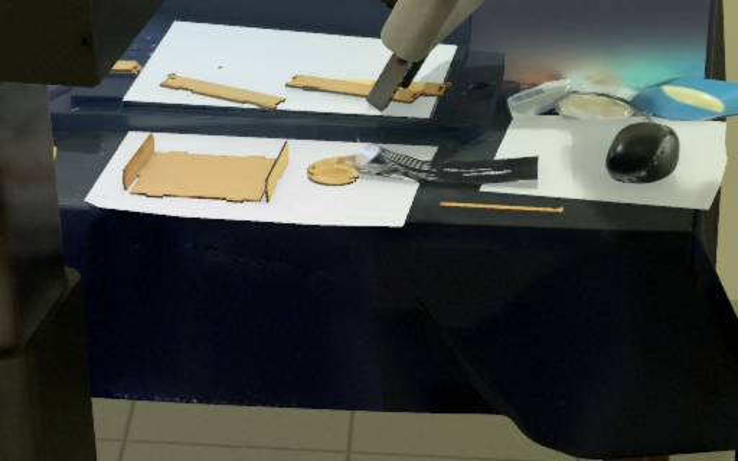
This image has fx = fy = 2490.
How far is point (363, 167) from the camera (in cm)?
224.9
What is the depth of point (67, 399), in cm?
187.4
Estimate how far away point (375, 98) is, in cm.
231.2
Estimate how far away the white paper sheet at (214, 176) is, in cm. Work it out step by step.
Actual span ≈ 29.2 cm
Opposite edges: (102, 171), (417, 187)
Apparent span = sqrt((417 - 102)^2 + (187 - 171)^2) = 315 px
Distance = focal length * actual span / apparent span = 2490 * 29.2 / 315 = 230.8 cm
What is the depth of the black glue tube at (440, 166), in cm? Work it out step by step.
Actual span ≈ 18.5 cm
Opposite edges: (334, 159), (537, 173)
Apparent span = sqrt((537 - 334)^2 + (173 - 159)^2) = 203 px
Distance = focal length * actual span / apparent span = 2490 * 18.5 / 203 = 226.9 cm
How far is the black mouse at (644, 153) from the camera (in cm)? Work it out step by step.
Actual span ≈ 6.6 cm
Opposite edges: (607, 153), (678, 153)
Apparent span = 678 - 607 = 71 px
Distance = focal length * actual span / apparent span = 2490 * 6.6 / 71 = 231.5 cm
